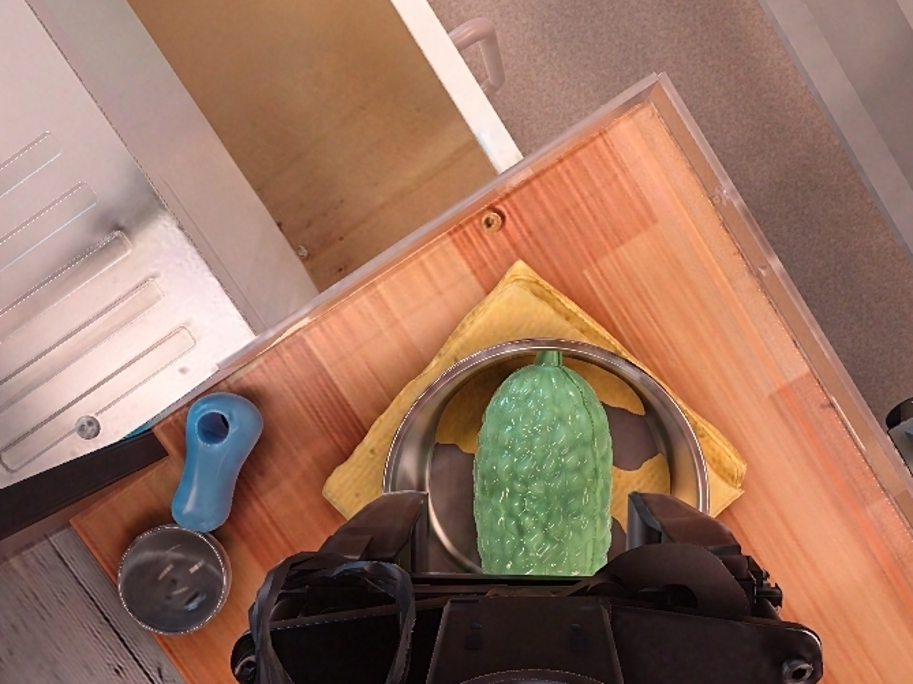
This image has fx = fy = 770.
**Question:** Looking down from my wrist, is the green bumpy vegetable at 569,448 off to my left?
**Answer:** no

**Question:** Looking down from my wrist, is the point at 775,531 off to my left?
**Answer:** no

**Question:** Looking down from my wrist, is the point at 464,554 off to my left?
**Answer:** yes

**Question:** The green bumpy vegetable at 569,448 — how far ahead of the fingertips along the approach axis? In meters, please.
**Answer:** Estimated 0.02 m.

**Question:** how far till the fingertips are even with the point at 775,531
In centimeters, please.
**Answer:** 6 cm from the fingertips.

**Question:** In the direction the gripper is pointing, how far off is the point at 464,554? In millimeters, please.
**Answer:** Looks like 61 mm.

